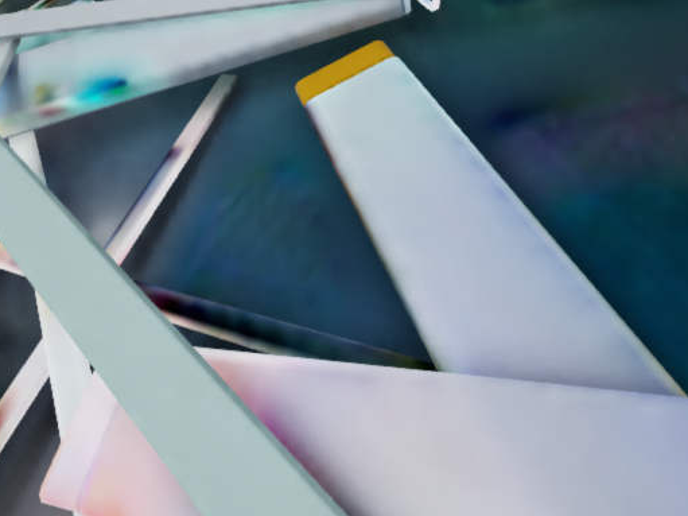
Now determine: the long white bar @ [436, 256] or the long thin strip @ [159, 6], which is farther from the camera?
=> the long thin strip
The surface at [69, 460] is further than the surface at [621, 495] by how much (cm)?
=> around 2.8 cm
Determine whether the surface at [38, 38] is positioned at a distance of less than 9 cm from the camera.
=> no
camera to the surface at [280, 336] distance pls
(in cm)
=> around 8.6 cm
